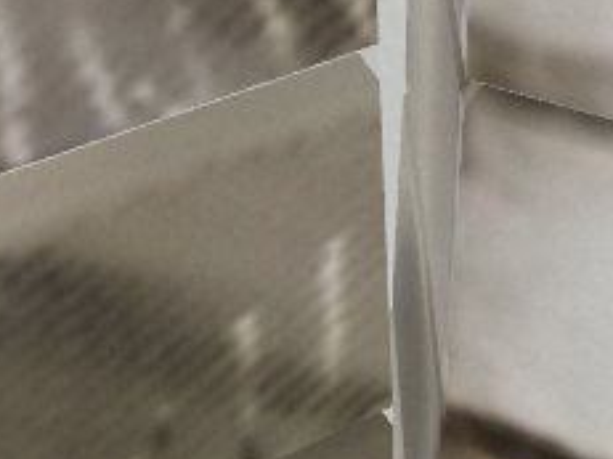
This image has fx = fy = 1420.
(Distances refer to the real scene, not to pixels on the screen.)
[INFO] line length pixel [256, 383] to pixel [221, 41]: 2.6 inches.
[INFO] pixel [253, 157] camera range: 8.0 inches.
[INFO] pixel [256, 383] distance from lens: 9.0 inches.
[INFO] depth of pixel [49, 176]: 7.5 inches.
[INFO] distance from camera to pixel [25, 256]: 7.6 inches.
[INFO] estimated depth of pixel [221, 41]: 7.3 inches.
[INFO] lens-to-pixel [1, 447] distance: 8.2 inches.
